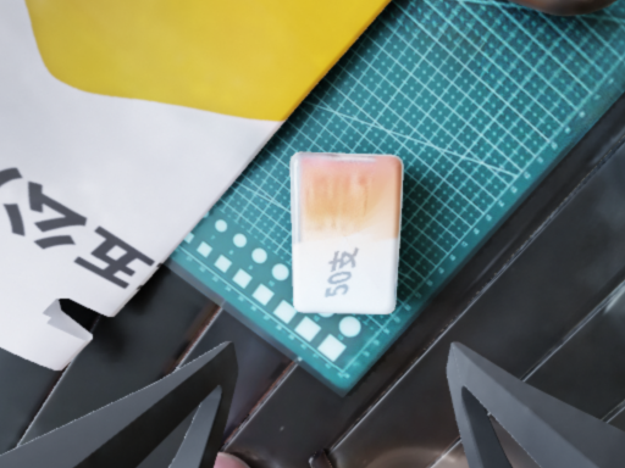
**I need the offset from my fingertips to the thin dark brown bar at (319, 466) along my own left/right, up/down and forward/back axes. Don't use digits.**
left seventeen millimetres, then down one hundred thirty-one millimetres, then forward forty-three millimetres

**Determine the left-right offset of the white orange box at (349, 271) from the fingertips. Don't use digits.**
right three millimetres

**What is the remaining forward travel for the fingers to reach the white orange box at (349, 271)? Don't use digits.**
fifty-two millimetres

